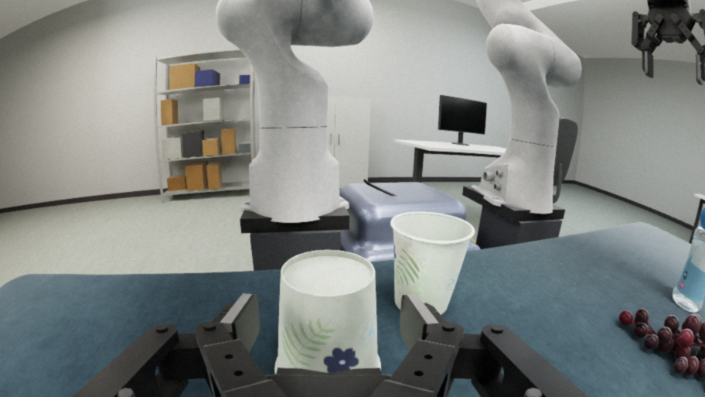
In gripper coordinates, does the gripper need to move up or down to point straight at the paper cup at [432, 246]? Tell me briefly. Move the gripper up.
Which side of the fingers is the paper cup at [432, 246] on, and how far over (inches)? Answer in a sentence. Measured sideways from the fingers, the position of the paper cup at [432, 246] is 3.1 inches to the right.
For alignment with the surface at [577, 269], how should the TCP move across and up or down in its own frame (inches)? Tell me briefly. It's 13.6 inches to the right and 1.7 inches down.
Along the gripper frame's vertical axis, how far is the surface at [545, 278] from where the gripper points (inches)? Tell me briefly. Move the gripper 1.8 inches down.
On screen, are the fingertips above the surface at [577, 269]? No.
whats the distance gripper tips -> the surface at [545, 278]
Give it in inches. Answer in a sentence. The separation between the fingertips and the surface at [545, 278] measures 12.3 inches.
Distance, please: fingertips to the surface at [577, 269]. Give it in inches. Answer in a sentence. The distance separating the surface at [577, 269] from the fingertips is 15.2 inches.
